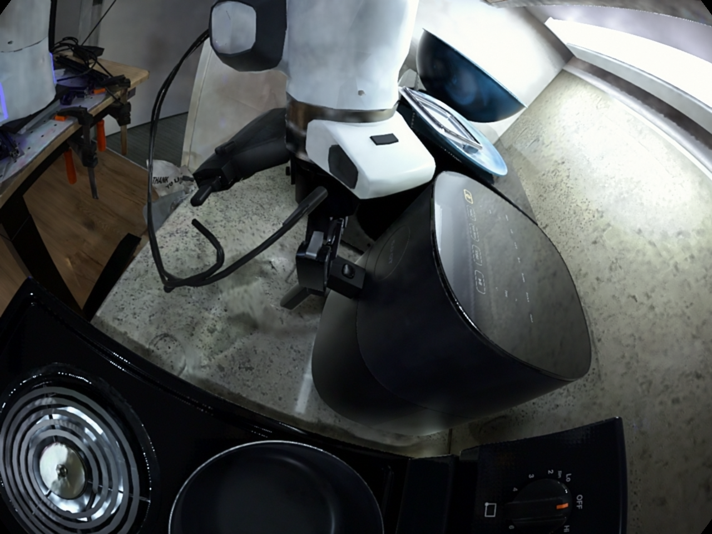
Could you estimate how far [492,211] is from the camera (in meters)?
0.335

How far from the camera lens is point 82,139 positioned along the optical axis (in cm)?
40.9

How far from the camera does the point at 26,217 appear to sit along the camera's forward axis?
1.162 feet

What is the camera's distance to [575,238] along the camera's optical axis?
412 mm

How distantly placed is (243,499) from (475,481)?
0.237 meters

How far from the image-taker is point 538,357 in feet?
0.717

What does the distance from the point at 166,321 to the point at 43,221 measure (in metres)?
1.482

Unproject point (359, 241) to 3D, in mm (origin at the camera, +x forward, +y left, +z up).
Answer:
(581, -6, 49)

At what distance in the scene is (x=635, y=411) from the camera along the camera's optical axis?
8.11 inches

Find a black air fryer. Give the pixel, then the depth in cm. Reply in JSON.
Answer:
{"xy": [463, 305], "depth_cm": 21.3}

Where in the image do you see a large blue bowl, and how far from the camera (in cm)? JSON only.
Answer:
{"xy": [438, 63], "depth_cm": 47.7}

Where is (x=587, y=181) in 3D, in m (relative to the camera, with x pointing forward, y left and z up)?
(0.424, -0.426, 0.157)

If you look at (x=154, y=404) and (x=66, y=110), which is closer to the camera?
(x=154, y=404)

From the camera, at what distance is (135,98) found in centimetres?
133.0

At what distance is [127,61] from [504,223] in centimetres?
200.4

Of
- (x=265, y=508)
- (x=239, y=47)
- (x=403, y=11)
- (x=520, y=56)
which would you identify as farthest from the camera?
(x=520, y=56)

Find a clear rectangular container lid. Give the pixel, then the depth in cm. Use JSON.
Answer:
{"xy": [422, 103], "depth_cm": 44.8}

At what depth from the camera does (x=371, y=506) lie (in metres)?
0.225

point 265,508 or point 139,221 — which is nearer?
point 265,508

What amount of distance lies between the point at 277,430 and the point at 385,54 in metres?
0.367
